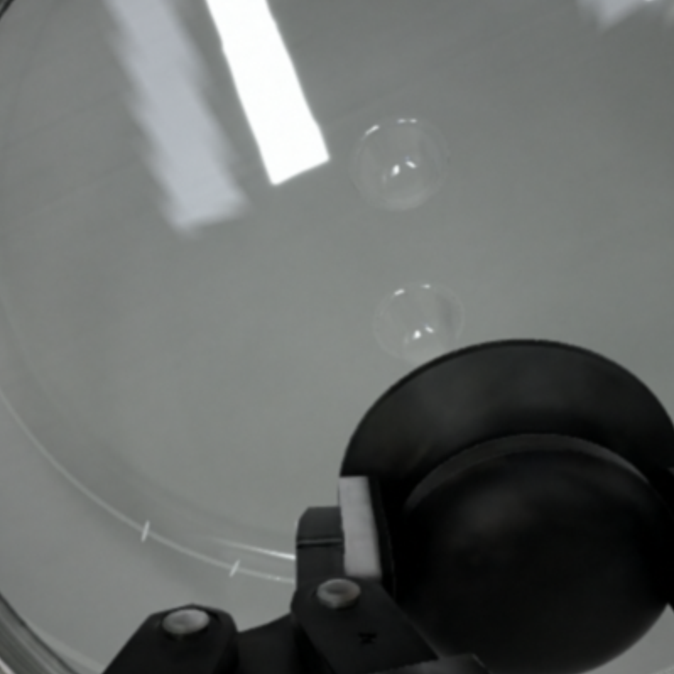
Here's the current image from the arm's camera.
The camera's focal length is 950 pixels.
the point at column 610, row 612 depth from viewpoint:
0.144m
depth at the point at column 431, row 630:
0.148m
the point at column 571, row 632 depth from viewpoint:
0.145m
